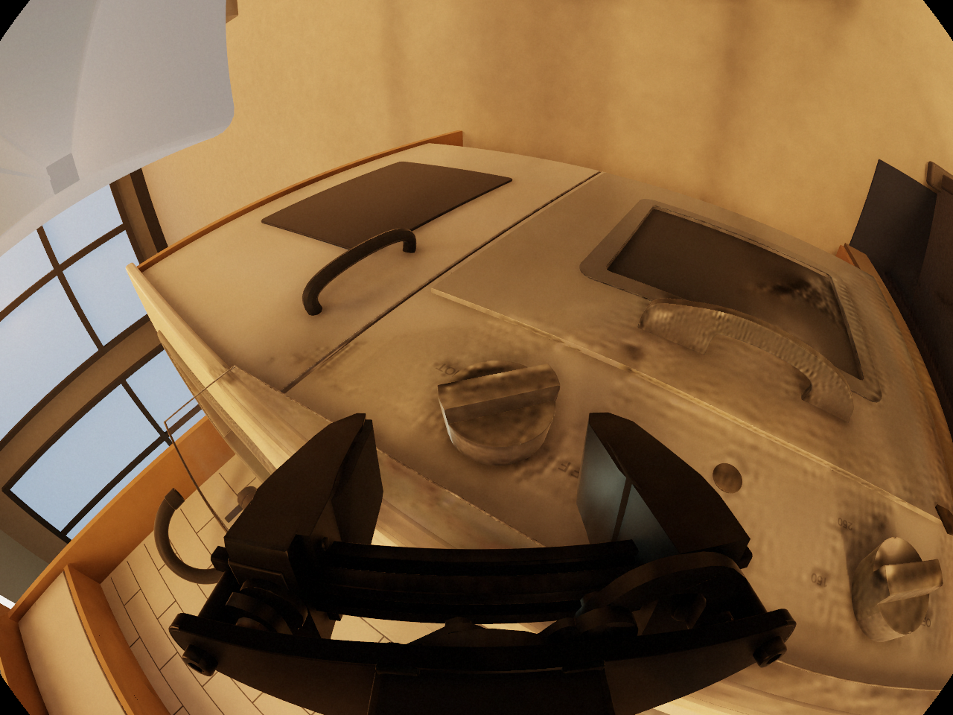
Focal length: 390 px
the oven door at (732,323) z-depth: 15.4 cm.
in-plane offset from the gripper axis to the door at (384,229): Left: 7.0 cm, then up: 5.9 cm.
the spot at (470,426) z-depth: 13.2 cm.
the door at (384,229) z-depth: 27.9 cm.
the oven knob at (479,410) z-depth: 13.3 cm.
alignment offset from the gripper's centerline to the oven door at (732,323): Right: 11.6 cm, then up: 2.2 cm.
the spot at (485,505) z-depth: 12.5 cm.
